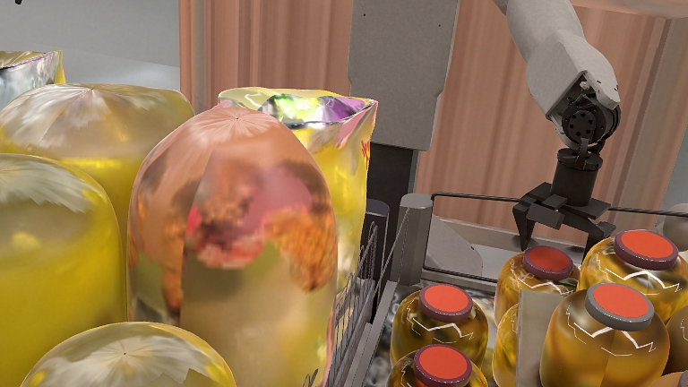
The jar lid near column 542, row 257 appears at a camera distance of 120.0 cm.
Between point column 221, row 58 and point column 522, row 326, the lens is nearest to point column 522, row 326.
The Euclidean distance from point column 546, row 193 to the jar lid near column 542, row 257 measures 10.2 cm.
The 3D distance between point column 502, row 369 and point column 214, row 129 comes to 52.4 cm.
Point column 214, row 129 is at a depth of 88.1 cm.
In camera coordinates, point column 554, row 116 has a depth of 115.6 cm.
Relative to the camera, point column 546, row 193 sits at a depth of 116.6 cm.
